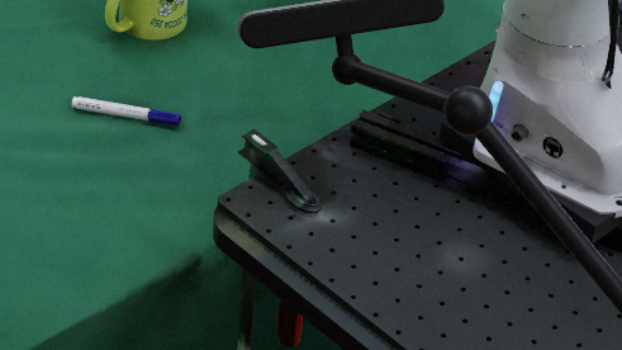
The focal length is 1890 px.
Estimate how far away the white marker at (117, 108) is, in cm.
229.3
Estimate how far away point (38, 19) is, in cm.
239.5
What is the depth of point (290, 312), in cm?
200.5
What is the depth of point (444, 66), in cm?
235.9
